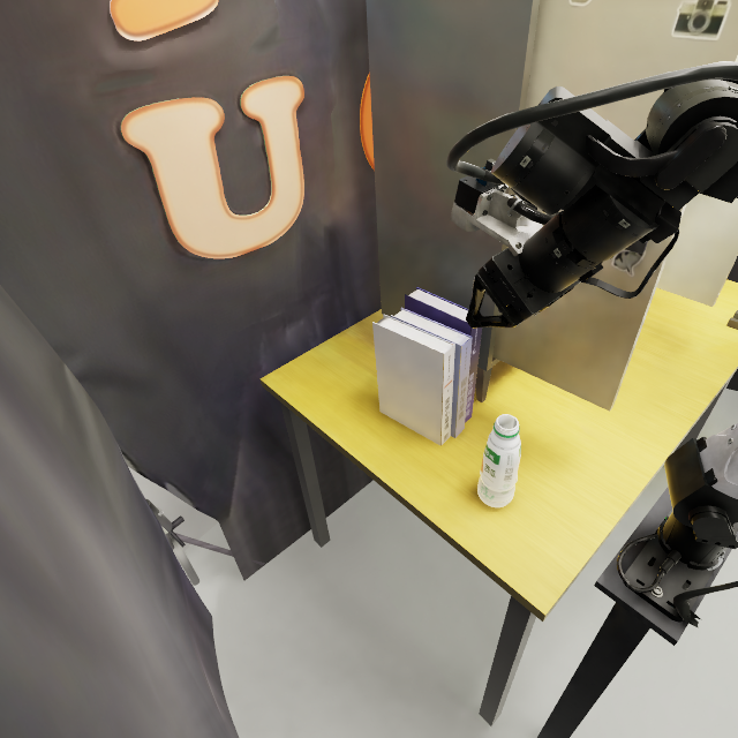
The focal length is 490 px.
Of point x=534, y=293 and the light blue book seen at x=459, y=352, the one sitting further away is the light blue book seen at x=459, y=352.
The real-world distance between point x=534, y=293 and the white bottle seen at x=502, y=472 is approximately 18.3 inches.
The white bottle seen at x=502, y=472 sits 32.8 inches from the camera.
From where the picture was taken, point x=717, y=42 is about 21.2 inches away.
From the look of it, point x=648, y=599 is 22.3 inches from the camera.
